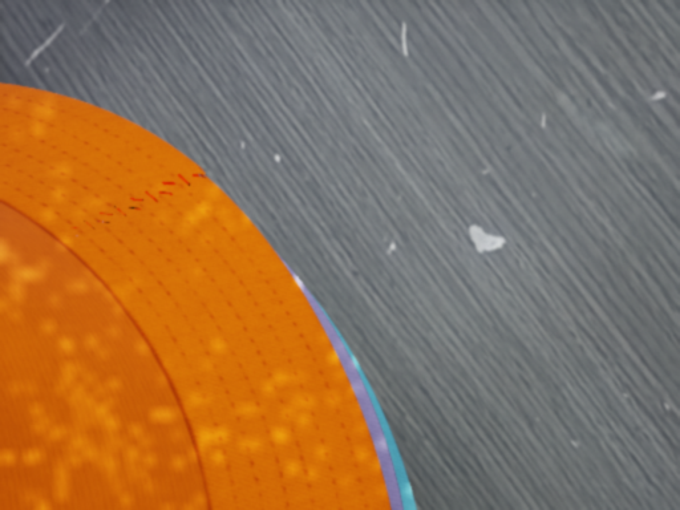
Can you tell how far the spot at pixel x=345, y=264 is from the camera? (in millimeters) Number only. 620
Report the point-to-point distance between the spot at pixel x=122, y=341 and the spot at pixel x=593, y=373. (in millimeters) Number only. 210
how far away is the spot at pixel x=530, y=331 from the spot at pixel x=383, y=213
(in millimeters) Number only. 56
